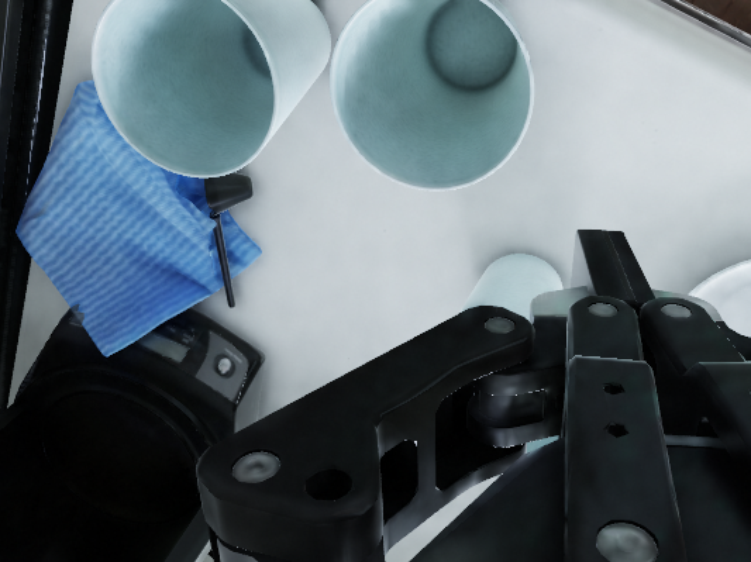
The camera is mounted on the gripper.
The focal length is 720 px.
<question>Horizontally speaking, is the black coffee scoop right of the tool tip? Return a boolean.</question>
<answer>False</answer>
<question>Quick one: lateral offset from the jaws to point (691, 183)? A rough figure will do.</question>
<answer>Right by 10 cm.</answer>
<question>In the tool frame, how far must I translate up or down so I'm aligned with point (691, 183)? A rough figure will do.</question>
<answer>Down by 7 cm.</answer>
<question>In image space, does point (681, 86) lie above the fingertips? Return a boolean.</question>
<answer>True.</answer>
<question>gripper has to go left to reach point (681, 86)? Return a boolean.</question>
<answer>False</answer>
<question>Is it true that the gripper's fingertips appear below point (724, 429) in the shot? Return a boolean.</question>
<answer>False.</answer>
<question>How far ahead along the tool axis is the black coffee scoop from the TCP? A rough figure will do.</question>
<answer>~29 cm.</answer>
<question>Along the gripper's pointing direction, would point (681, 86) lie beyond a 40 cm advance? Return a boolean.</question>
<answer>False</answer>
